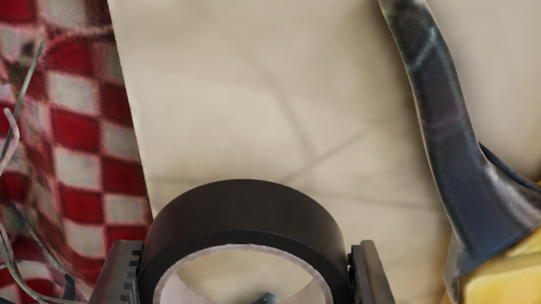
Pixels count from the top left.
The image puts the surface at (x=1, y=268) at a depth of 10.2 inches.
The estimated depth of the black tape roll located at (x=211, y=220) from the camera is 5.9 inches.
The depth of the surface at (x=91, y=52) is 7.3 inches.
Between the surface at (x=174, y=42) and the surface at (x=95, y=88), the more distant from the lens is the surface at (x=95, y=88).
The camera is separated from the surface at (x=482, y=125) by 7.2 inches.
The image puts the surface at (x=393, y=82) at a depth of 6.8 inches.
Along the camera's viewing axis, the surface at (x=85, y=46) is 7.3 inches out.
